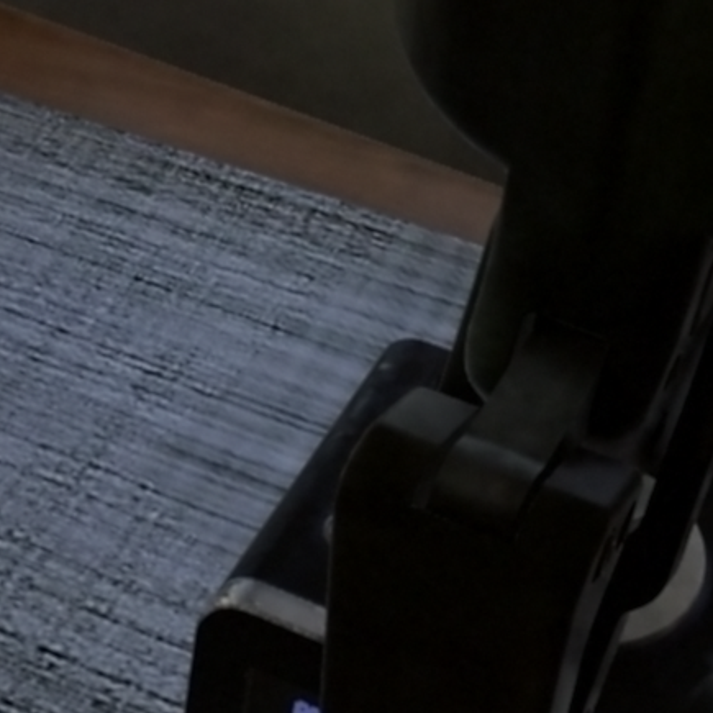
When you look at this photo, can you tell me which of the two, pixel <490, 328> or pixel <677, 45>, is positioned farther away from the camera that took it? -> Pixel <490, 328>, by depth.
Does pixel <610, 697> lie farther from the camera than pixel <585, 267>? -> Yes
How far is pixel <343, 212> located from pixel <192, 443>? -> I get 8.9 cm.
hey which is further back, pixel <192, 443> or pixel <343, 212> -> Pixel <343, 212> is deeper.
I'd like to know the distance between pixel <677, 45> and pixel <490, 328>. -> Roughly 4.0 cm in a straight line.
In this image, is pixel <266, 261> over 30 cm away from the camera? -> Yes
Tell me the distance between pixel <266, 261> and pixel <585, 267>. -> It's about 25.9 cm.
